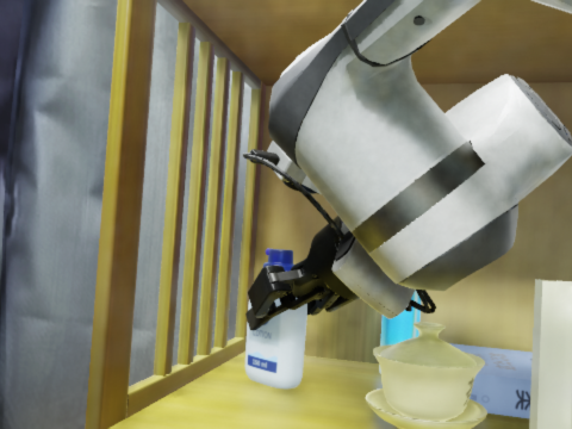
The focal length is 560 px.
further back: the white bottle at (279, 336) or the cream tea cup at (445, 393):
the white bottle
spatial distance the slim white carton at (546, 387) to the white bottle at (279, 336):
24.9 cm
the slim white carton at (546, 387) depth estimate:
46.1 cm
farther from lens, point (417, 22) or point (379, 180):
point (379, 180)
